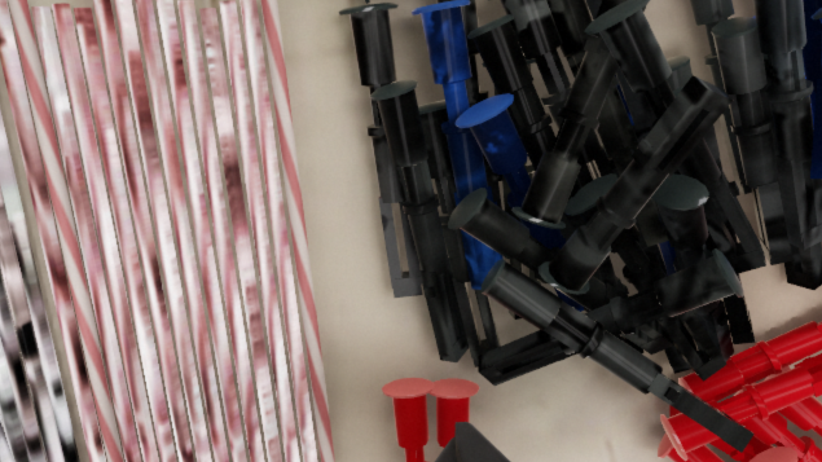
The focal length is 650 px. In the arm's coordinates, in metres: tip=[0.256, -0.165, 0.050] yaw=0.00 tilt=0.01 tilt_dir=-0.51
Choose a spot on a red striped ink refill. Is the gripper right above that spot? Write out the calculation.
Red striped ink refill: pixel (220, 108)
Spot straight below the gripper: (459, 424)
Offset right in the image ≈ -0.046 m
Offset up in the image ≈ 0.066 m
Image right, in the arm's axes = (cos(yaw), sin(yaw)) = (cos(0.00), sin(0.00)) = (1.000, 0.000)
Image up, in the arm's axes = (-sin(yaw), cos(yaw)) = (0.000, 1.000)
Move = offset right × image right + offset up × image up = -0.046 × (1.000, 0.000) + 0.066 × (0.000, 1.000) = (-0.046, 0.066) m
Goal = tip + move = (0.256, -0.165) + (-0.046, 0.066) = (0.210, -0.099) m
Distance to move = √((-0.046)² + 0.066²) = 0.080 m
Lined up (within 0.02 m)? 0.080 ≥ 0.02, so no
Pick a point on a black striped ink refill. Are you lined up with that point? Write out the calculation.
Black striped ink refill: pixel (21, 245)
Spot straight below the gripper: (459, 424)
Offset right in the image ≈ -0.088 m
Offset up in the image ≈ 0.038 m
Image right, in the arm's axes = (cos(yaw), sin(yaw)) = (cos(0.00), sin(0.00)) = (1.000, 0.000)
Image up, in the arm's axes = (-sin(yaw), cos(yaw)) = (0.000, 1.000)
Move = offset right × image right + offset up × image up = -0.088 × (1.000, 0.000) + 0.038 × (0.000, 1.000) = (-0.088, 0.038) m
Goal = tip + move = (0.256, -0.165) + (-0.088, 0.038) = (0.168, -0.127) m
Distance to move = √((-0.088)² + 0.038²) = 0.096 m
Lined up (within 0.02 m)? 0.096 ≥ 0.02, so no
